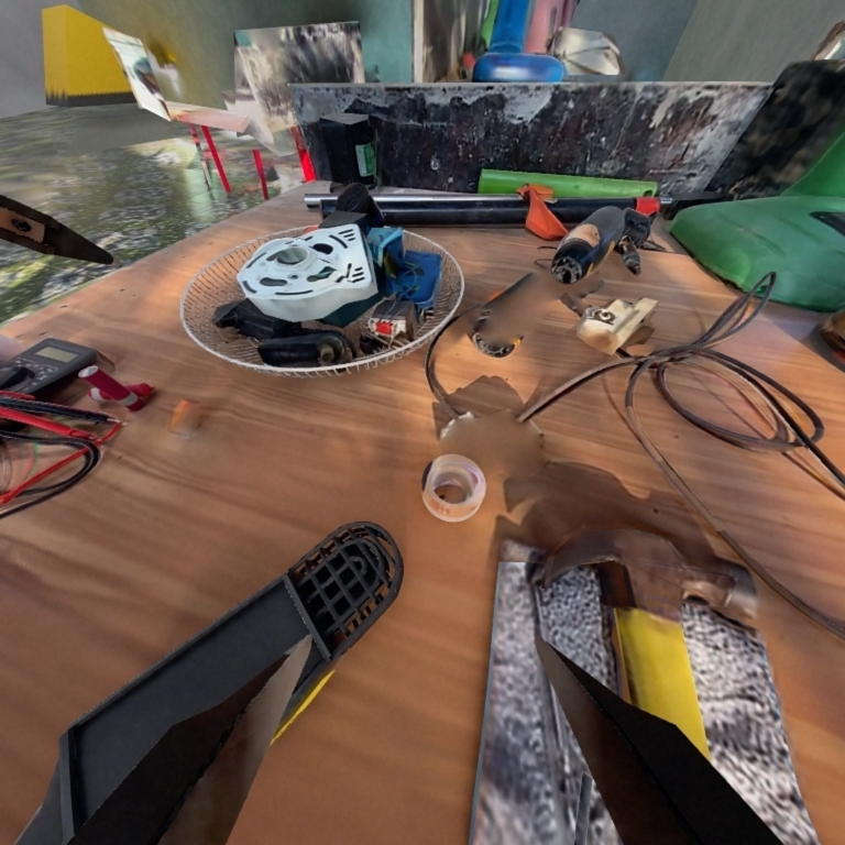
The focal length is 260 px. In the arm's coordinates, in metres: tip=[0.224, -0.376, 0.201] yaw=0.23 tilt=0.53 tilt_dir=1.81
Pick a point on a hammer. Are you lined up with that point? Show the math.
Hammer: pixel (659, 661)
Going straight down, the gripper lands at: (424, 620)
Offset right in the picture ≈ 0.122 m
Offset up in the picture ≈ -0.016 m
Picture right, in the arm's axes = (cos(yaw), sin(yaw)) = (cos(0.23), sin(0.23)) = (0.974, 0.228)
Picture up, in the arm's axes = (-sin(yaw), cos(yaw)) = (-0.228, 0.974)
Move = offset right × picture right + offset up × picture up = 0.122 × (0.974, 0.228) + (-0.016) × (-0.228, 0.974) = (0.122, 0.012) m
Target = tip + move = (0.224, -0.376) + (0.122, 0.012) = (0.346, -0.364) m
Length of the move = √(0.122² + 0.012²) = 0.123 m
Lined up (within 0.02 m)? 0.123 ≥ 0.02, so no
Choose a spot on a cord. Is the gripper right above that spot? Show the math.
Cord: pixel (799, 607)
Going straight down, the gripper lands at: (424, 620)
Offset right in the picture ≈ 0.242 m
Offset up in the picture ≈ 0.006 m
Picture right, in the arm's axes = (cos(yaw), sin(yaw)) = (cos(0.23), sin(0.23)) = (0.974, 0.228)
Picture up, in the arm's axes = (-sin(yaw), cos(yaw)) = (-0.228, 0.974)
Move = offset right × picture right + offset up × picture up = 0.242 × (0.974, 0.228) + 0.006 × (-0.228, 0.974) = (0.234, 0.061) m
Target = tip + move = (0.224, -0.376) + (0.234, 0.061) = (0.458, -0.315) m
Length of the move = √(0.234² + 0.061²) = 0.242 m
Lined up (within 0.02 m)? 0.242 ≥ 0.02, so no
